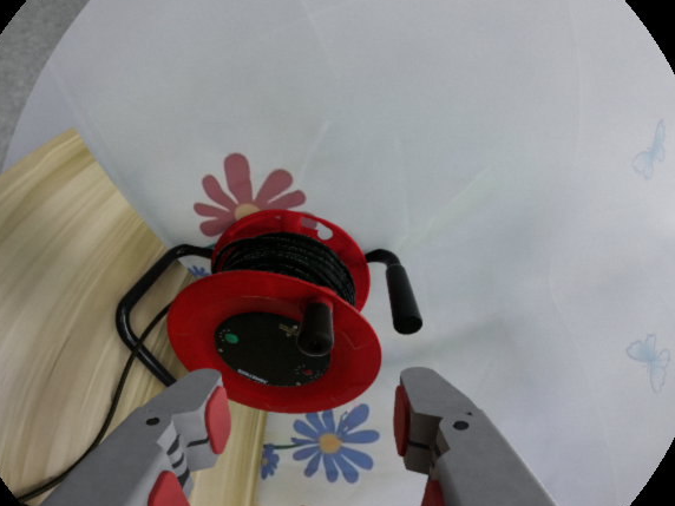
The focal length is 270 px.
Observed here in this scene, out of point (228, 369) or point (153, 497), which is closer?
point (153, 497)

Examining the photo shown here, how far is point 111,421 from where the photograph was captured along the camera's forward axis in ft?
0.627

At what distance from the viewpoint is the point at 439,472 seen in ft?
0.182

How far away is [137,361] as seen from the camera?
10.30 inches

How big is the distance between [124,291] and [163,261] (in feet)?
0.253

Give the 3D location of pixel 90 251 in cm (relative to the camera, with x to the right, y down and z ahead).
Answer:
(-30.0, -0.2, 23.3)

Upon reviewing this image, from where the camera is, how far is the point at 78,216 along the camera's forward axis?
221 millimetres

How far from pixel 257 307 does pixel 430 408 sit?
186 mm

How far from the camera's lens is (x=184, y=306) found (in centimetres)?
22.9

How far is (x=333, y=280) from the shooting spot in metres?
0.309

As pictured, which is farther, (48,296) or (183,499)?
(48,296)

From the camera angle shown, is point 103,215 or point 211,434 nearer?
point 211,434

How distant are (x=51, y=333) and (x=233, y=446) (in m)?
0.345

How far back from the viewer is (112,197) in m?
0.278

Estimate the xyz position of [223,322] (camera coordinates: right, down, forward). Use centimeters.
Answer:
(-11.6, 7.1, 25.4)

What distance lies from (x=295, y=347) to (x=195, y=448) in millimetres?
185

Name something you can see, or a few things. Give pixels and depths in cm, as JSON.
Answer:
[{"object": "black cable", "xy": [139, 342], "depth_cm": 24.3}, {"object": "red cable reel", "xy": [273, 322], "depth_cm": 25.0}]

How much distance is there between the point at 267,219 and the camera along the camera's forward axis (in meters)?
0.340
